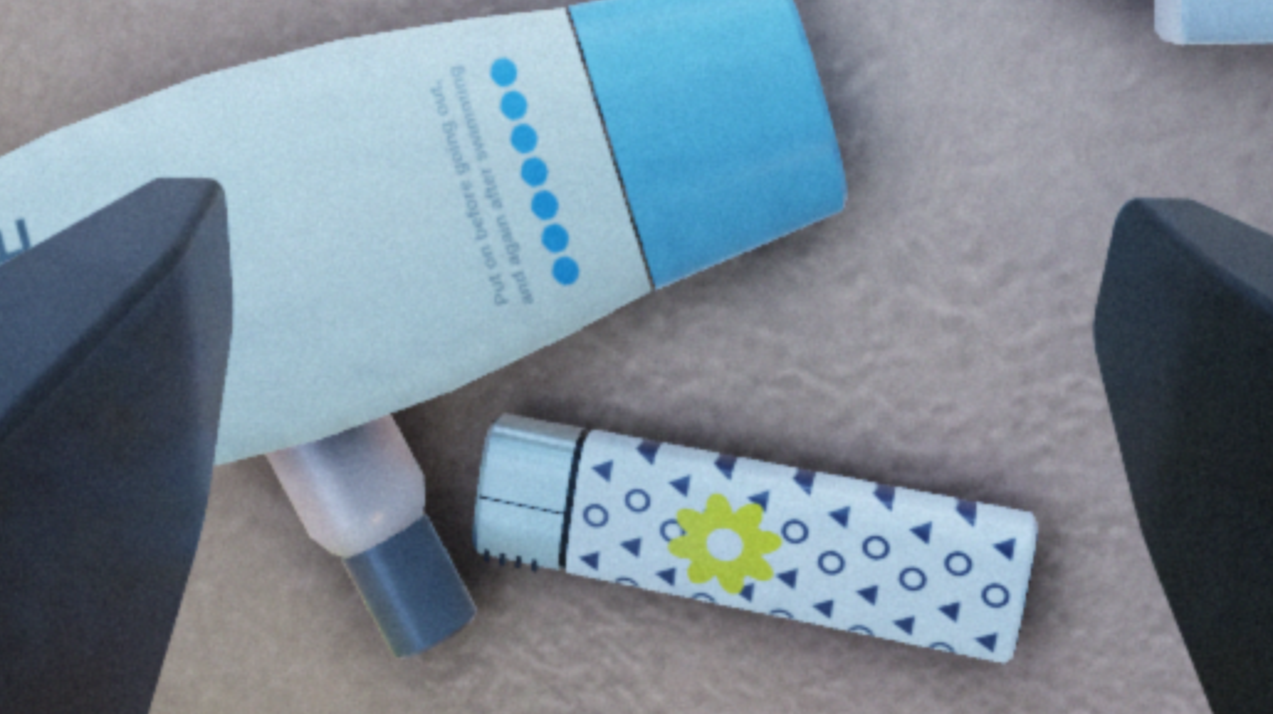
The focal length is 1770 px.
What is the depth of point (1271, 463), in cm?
9.0
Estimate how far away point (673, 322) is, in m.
0.277
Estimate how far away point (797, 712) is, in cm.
28.4
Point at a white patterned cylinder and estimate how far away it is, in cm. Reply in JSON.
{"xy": [809, 559], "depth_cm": 26.6}
